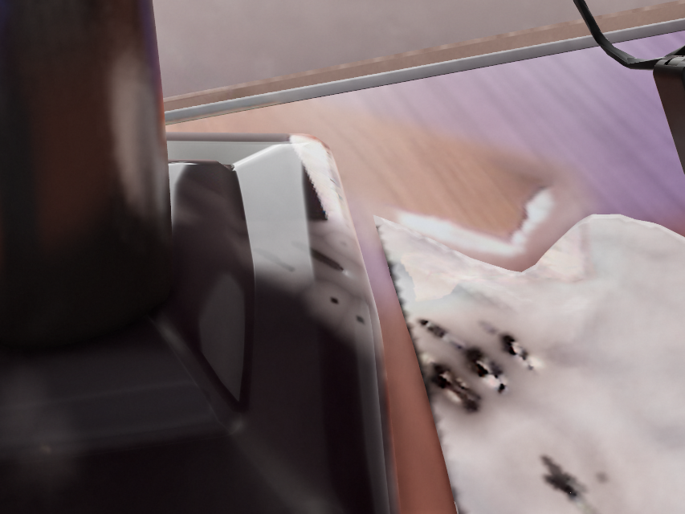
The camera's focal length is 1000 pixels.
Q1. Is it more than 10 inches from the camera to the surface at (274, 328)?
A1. Yep.

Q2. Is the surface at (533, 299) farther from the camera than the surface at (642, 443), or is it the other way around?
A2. The surface at (533, 299).

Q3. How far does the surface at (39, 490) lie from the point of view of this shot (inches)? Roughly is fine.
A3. 16 inches.

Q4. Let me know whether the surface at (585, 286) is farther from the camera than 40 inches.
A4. Nope.

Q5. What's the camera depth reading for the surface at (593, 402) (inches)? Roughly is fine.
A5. 19 inches.

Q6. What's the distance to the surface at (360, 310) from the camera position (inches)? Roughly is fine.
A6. 19 inches.

